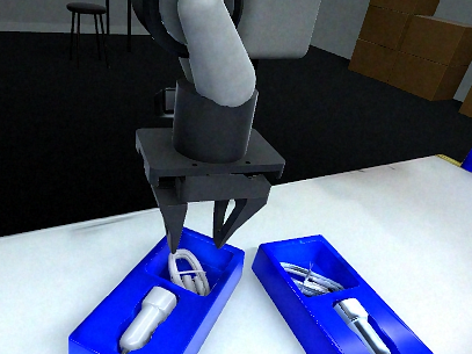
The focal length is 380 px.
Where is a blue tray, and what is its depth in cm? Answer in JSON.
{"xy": [96, 349], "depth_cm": 26.4}
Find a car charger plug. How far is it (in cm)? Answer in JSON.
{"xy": [350, 312], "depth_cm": 31.5}
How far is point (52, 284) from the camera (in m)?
0.347
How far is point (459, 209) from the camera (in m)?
0.554
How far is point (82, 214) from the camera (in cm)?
161.4
